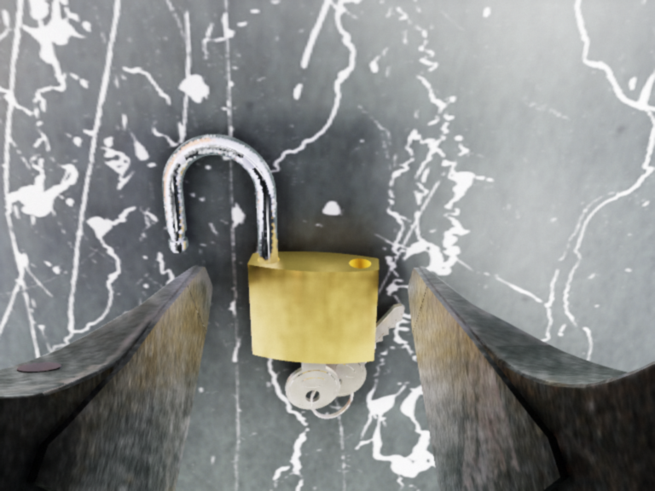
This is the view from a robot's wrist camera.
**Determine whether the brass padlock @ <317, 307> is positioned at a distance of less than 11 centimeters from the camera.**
no

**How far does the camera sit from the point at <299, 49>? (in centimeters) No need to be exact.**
14 centimeters

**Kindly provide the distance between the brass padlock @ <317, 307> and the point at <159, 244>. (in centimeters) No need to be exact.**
5 centimeters

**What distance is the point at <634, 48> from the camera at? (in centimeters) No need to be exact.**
14 centimeters

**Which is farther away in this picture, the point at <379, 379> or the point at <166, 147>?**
the point at <379, 379>

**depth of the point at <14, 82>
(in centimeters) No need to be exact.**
14 centimeters

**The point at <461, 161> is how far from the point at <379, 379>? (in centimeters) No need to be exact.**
8 centimeters

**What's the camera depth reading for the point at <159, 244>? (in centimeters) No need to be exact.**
16 centimeters

